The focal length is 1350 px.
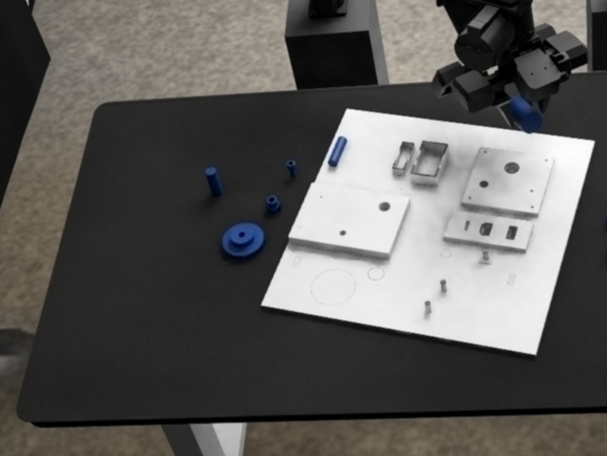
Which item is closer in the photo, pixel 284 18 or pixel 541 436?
pixel 541 436

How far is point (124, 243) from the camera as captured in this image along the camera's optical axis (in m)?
1.986

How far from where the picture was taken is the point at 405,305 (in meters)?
1.819

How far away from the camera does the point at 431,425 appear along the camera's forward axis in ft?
8.512

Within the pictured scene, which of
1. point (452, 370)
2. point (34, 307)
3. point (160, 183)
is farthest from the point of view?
point (34, 307)

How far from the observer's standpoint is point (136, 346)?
6.101 feet

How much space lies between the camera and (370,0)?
224.9 cm

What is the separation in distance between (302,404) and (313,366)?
6.0cm

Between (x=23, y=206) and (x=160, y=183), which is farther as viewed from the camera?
(x=23, y=206)

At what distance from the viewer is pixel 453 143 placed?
1.994 metres

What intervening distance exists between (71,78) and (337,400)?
1890 millimetres

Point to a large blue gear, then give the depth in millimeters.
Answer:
[237,248], 1929 millimeters

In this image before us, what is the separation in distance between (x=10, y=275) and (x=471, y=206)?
4.716 ft

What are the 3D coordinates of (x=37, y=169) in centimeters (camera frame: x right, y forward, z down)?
(-63.0, 323.3, -14.0)

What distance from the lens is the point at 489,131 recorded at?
1.998 meters

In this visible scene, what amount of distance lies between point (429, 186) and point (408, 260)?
0.138m

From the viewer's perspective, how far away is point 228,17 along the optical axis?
3478mm

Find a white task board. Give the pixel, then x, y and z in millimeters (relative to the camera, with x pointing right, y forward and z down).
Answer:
(446, 252), at (198, 1865, 33)

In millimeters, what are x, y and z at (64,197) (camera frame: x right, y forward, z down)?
(-555, 3156, -70)
